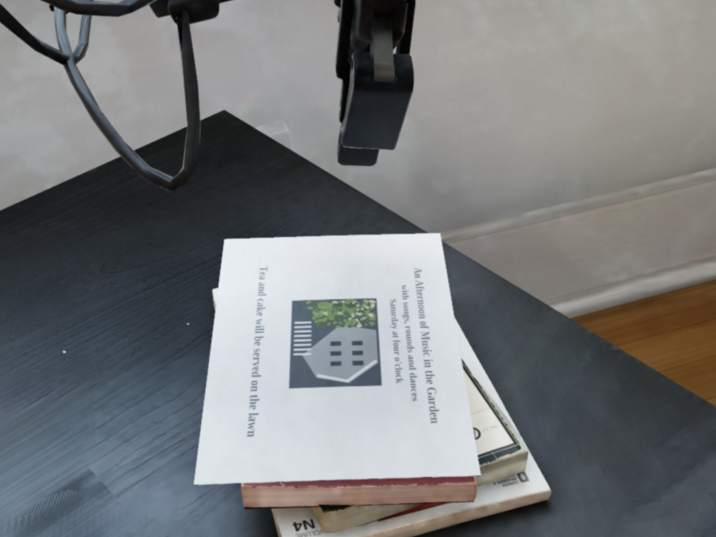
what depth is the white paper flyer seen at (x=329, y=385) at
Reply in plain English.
Relative to the camera, the white paper flyer seen at (x=329, y=385) sits at a depth of 47.5 cm.
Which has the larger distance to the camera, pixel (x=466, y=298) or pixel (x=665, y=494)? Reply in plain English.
Of pixel (x=466, y=298) and pixel (x=665, y=494), the camera is farther from pixel (x=466, y=298).
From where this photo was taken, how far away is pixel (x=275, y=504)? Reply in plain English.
The distance between the camera and pixel (x=275, y=504) comes out to 43.9 cm.
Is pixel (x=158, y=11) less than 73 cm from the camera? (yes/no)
yes
